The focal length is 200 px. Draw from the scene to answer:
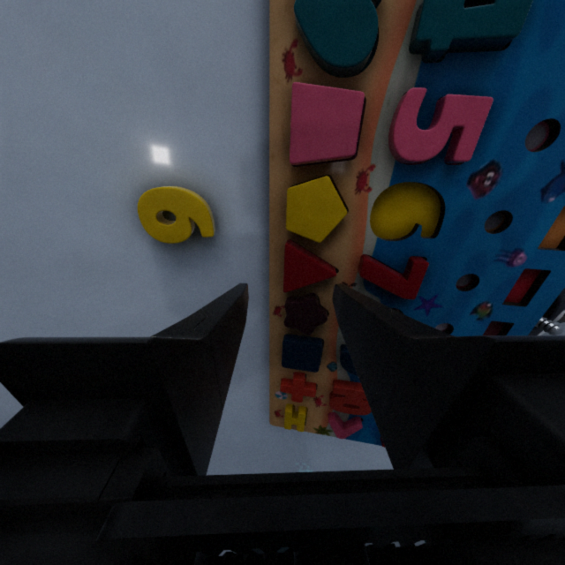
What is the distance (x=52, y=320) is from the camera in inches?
5.30

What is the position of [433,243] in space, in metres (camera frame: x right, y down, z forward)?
(0.088, -0.023, 0.118)

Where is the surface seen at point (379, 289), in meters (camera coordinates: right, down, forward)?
(0.065, 0.004, 0.136)

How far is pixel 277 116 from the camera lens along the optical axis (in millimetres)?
102

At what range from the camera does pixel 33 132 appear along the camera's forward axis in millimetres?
94

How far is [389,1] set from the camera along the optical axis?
8.0 cm

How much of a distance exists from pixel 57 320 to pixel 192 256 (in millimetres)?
100

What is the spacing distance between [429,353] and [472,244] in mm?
104

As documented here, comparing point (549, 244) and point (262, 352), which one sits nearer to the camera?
point (549, 244)

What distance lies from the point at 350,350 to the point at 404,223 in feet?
0.27

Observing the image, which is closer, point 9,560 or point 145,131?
point 9,560

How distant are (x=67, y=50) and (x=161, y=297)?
123 millimetres

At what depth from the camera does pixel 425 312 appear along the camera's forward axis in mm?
138

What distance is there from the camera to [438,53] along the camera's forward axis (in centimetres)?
8.1

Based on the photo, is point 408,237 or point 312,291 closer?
point 408,237

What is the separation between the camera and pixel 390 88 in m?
0.09

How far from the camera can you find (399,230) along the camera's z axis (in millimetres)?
122

